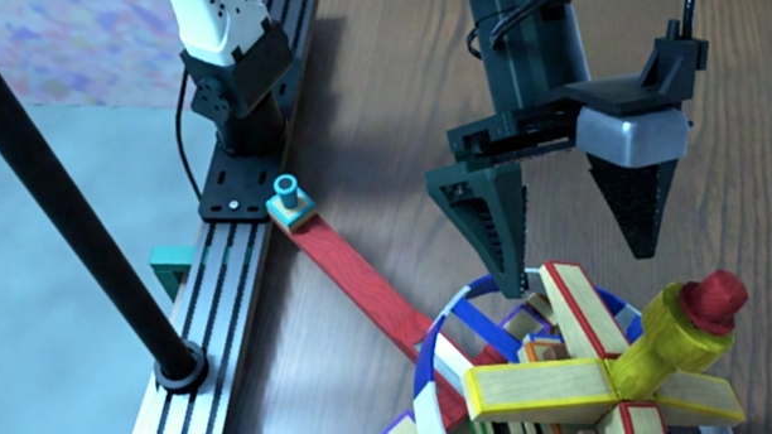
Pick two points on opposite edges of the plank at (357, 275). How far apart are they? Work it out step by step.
Real size: about 3.1 cm
Opposite edges: (342, 291), (368, 265)
Size in pixels = sqrt((368 - 342)^2 + (291 - 265)^2) = 37 px
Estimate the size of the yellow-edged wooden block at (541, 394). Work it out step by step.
Real size: about 10.0 cm
Opposite edges: (465, 400), (614, 389)
Size in pixels = sqrt((614 - 465)^2 + (400 - 389)^2) = 149 px
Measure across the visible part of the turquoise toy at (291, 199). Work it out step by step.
Real size: about 3.4 cm
Opposite edges: (272, 215), (302, 191)
Size in pixels = sqrt((302 - 272)^2 + (215 - 191)^2) = 38 px
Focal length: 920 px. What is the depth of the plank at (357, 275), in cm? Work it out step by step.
Distance = focal length * real size / size in pixels = 920 * 3.1 / 37 = 77.1 cm
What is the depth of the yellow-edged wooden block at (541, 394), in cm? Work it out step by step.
Distance = focal length * real size / size in pixels = 920 * 10.0 / 149 = 61.7 cm
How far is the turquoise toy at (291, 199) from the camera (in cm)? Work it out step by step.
Distance = focal length * real size / size in pixels = 920 * 3.4 / 38 = 82.3 cm
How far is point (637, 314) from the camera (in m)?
0.736
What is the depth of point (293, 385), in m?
0.774
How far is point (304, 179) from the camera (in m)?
0.917
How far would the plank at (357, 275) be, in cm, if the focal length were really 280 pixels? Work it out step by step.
Distance = focal length * real size / size in pixels = 280 * 3.1 / 37 = 23.5 cm
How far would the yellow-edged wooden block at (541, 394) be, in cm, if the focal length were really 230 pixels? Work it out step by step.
Distance = focal length * real size / size in pixels = 230 * 10.0 / 149 = 15.4 cm
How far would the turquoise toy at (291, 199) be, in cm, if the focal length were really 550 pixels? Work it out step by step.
Distance = focal length * real size / size in pixels = 550 * 3.4 / 38 = 49.2 cm
